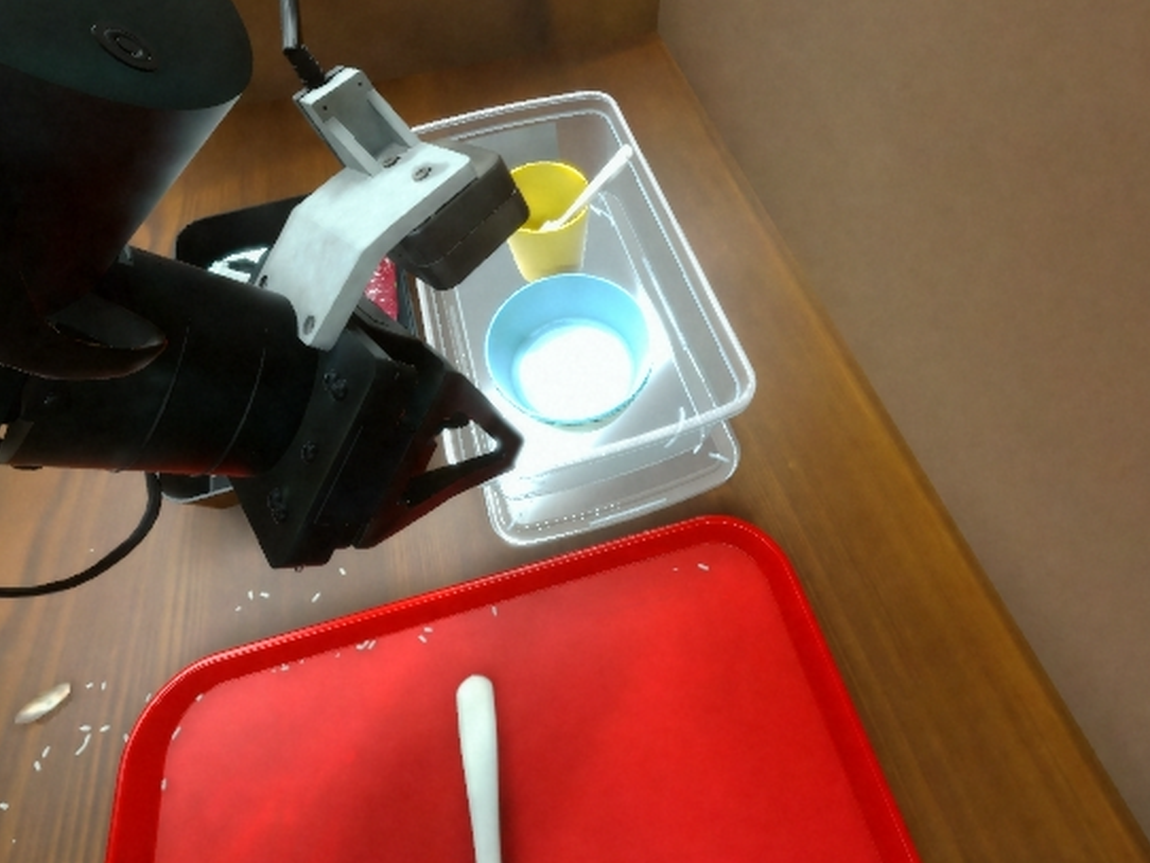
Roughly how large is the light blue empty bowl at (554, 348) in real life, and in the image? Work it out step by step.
Real size ≈ 12.1 cm
Edge pixels: (485, 348), (655, 348)
Size in the image = 655 - 485 = 170 px
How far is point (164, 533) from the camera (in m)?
0.393
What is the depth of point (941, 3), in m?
0.306
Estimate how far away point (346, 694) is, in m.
0.337
